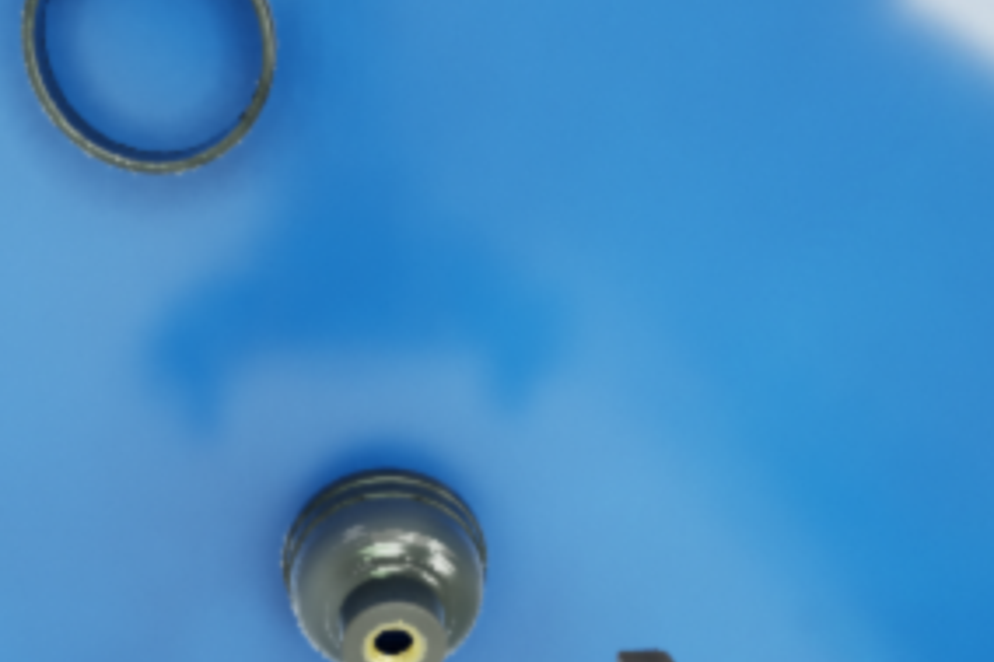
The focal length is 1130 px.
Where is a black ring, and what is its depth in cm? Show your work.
Pixel: (187, 159)
Endpoints: (21, 42), (276, 42)
Size in pixels = 276 − 21 = 255 px
Physical size ≈ 4.0 cm
Depth = focal length × physical size / size in pixels = 1130 × 4.0 / 255 = 17.7 cm
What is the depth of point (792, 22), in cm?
18.9
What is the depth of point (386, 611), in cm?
19.9
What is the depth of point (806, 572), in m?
0.24
